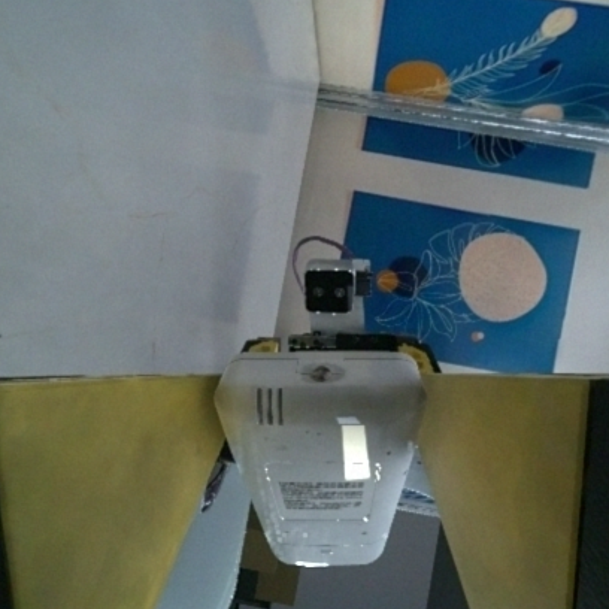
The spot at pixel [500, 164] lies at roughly 64.5cm from the camera.
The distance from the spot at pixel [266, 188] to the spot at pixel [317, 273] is 27.7cm.
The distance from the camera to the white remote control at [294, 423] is 6.7cm.
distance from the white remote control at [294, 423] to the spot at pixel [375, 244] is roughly 69.9cm
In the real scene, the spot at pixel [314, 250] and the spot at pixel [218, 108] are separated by 48.6cm, point to point.
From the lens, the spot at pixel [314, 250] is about 73.1cm away.
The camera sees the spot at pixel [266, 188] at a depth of 42.9cm.
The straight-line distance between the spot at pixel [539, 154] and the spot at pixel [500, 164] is 10.7cm.
